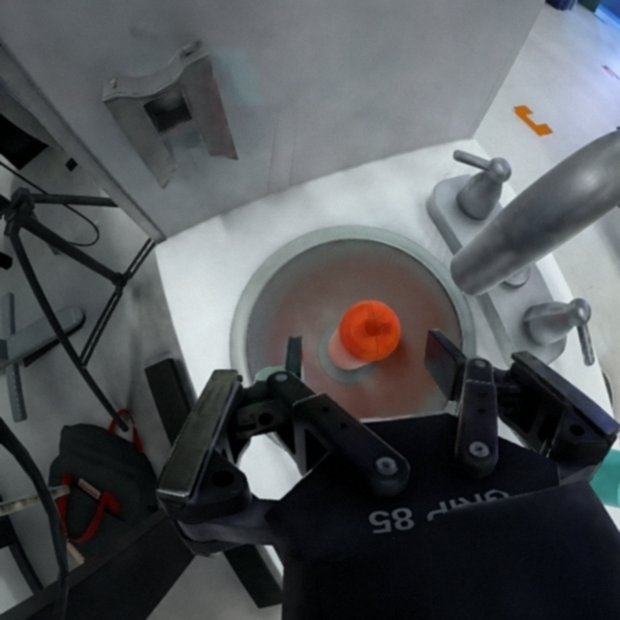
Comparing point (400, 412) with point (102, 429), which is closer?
point (400, 412)

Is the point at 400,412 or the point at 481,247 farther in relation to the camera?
the point at 400,412

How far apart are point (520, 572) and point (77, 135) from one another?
0.20 metres

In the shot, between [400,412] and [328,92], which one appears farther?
[400,412]

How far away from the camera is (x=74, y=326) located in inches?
25.41

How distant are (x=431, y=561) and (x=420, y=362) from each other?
0.22m

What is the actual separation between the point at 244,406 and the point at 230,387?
0.037 feet

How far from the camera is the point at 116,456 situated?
538 millimetres

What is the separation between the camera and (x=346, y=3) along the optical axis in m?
0.10

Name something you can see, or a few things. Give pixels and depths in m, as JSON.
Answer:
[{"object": "tap spout", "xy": [578, 203], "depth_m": 0.059}, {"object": "faucet handle", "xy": [475, 194], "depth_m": 0.184}, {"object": "grey panel", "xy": [38, 122], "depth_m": 0.103}]

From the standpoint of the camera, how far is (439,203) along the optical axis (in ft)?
0.68

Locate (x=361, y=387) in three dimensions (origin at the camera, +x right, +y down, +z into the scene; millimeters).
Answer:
(42, 63, 251)

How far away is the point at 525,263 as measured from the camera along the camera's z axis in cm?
8.1

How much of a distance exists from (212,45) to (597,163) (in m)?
0.15

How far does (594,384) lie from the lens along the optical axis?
0.612 feet

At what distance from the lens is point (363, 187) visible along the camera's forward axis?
0.23m

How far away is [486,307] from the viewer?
0.645ft

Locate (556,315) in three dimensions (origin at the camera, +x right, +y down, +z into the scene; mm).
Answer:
(152, 3, 154)
